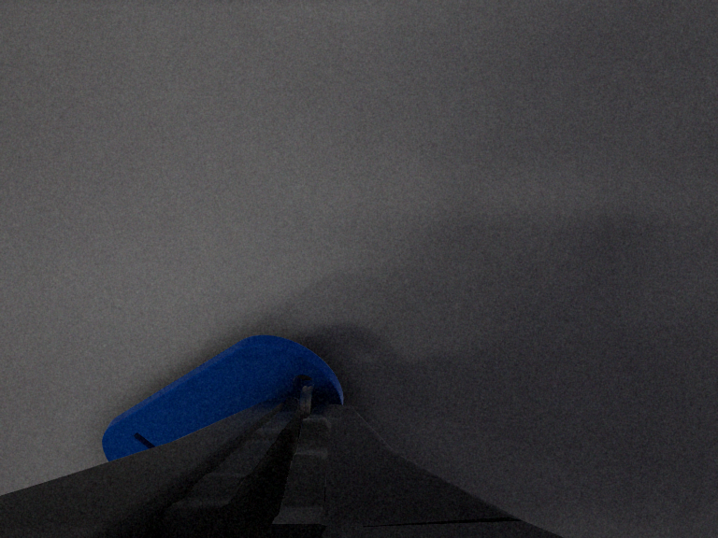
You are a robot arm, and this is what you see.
Judge whether the point at x=545, y=443 lies more than 30 centimetres away from the camera. Answer yes or no. no
From this vantage point, how far off is the point at x=47, y=213 in centimeters? ~11.6 centimetres
Say the depth of the point at x=455, y=46. I need it in centimeters. ~11.5 centimetres
How far do you reckon the point at x=455, y=46 is from the point at x=310, y=332 in centimeters? ~6.4 centimetres
How long would a straight line from the point at x=47, y=213 to the point at x=330, y=14 be in centimeters? ~6.9 centimetres
What's the depth to the point at x=207, y=433 in centimeters? ~6.1 centimetres
